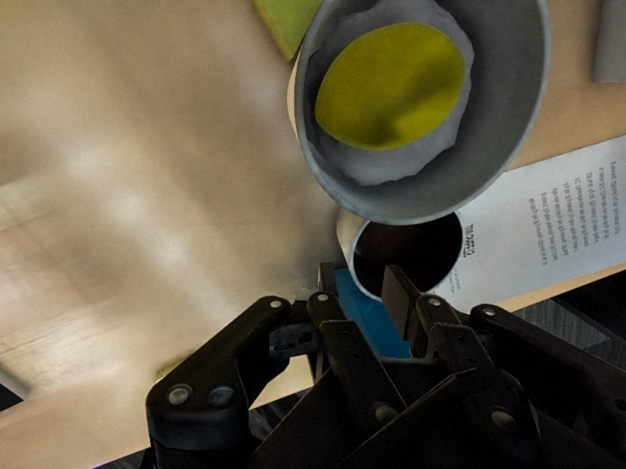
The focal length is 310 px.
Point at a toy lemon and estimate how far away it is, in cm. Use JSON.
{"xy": [403, 91], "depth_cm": 8.9}
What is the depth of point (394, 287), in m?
0.147
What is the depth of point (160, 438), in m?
0.069
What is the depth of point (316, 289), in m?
0.137
